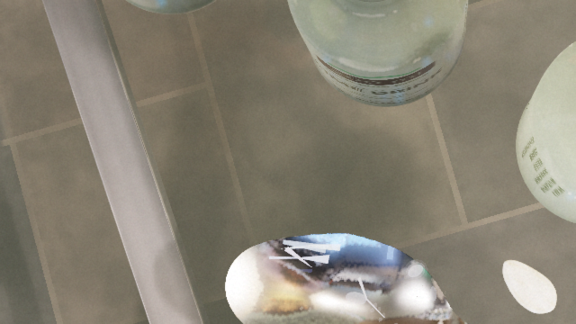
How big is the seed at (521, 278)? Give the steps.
True size ≈ 2.1 cm
Endpoints: (504, 261), (552, 310)
Size in pixels = √((552 − 504)² + (310 − 261)²) = 69 px
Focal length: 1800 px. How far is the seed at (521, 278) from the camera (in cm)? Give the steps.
Depth = focal length × true size ÷ size in pixels = 1800 × 2.1 ÷ 69 = 54.8 cm
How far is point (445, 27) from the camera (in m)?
0.464
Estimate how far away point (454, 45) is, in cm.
50.2
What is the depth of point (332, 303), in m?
0.560
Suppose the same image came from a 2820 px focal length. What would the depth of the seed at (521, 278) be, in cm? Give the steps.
Depth = focal length × true size ÷ size in pixels = 2820 × 2.1 ÷ 69 = 85.8 cm
